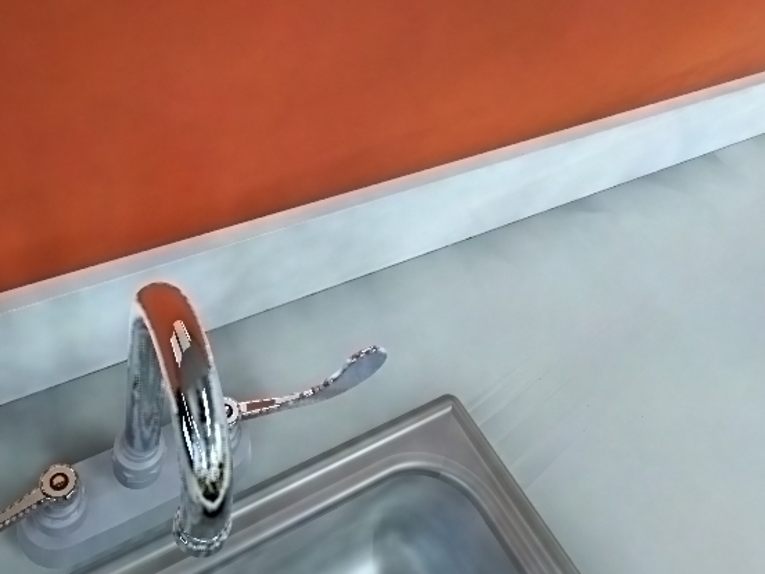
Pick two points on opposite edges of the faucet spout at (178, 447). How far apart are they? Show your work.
Physical size ≈ 11.1 cm
Edge pixels: (155, 283), (194, 557)
Apparent size = √((194 - 155)² + (557 - 283)²) = 277 px
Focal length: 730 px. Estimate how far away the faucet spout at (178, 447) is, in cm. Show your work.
Distance = focal length · physical size / apparent size = 730 · 11.1 / 277 = 29.3 cm
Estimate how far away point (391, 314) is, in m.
0.610
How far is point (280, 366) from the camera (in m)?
0.556
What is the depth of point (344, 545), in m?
0.564
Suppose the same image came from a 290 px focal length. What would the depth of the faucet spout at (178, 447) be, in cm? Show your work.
Distance = focal length · physical size / apparent size = 290 · 11.1 / 277 = 11.6 cm
